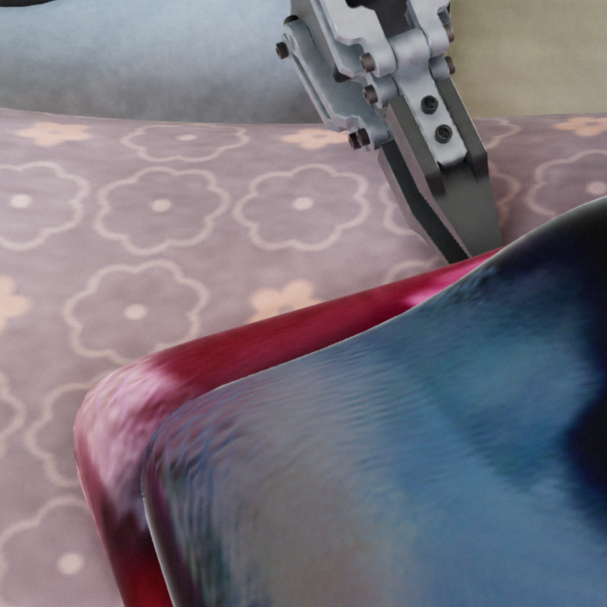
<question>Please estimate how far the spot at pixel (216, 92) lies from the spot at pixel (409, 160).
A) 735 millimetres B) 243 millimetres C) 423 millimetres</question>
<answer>C</answer>
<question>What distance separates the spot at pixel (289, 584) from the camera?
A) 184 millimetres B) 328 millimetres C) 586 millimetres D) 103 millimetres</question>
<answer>B</answer>
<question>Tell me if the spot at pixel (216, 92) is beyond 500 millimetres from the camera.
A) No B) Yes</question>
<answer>B</answer>
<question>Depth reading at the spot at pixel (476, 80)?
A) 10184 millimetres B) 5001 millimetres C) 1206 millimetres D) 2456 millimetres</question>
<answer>C</answer>
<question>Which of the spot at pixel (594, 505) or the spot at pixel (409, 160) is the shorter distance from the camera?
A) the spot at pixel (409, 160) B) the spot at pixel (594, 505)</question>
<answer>B</answer>
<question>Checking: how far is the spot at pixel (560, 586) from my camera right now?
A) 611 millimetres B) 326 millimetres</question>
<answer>B</answer>
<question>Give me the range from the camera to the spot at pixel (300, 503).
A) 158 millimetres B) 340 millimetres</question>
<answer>B</answer>
